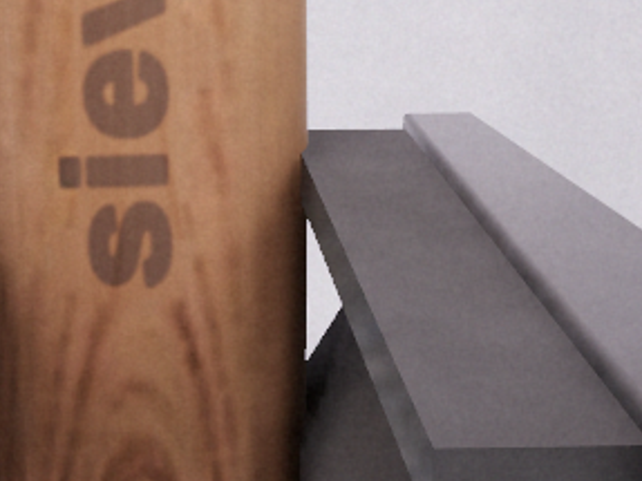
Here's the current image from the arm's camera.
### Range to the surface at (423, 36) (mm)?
Approx. 259mm.

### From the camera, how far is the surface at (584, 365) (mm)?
Approx. 68mm.

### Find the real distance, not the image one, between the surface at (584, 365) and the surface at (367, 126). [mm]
Approx. 186mm.

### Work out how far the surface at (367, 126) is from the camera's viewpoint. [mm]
Approx. 252mm.

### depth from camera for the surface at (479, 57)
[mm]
Approx. 262mm.

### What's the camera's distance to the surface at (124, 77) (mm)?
Approx. 98mm.

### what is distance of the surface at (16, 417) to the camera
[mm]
Approx. 101mm.

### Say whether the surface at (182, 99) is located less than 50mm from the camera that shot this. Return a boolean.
False

